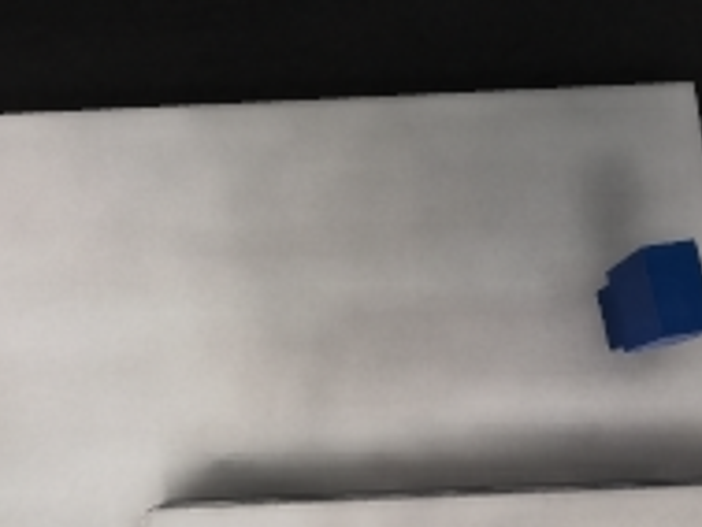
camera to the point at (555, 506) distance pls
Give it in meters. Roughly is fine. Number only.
0.12

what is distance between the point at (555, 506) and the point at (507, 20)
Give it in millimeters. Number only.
145

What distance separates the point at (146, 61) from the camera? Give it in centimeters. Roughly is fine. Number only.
18

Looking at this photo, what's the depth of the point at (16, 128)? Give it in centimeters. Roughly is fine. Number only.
17

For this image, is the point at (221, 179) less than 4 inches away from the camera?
No

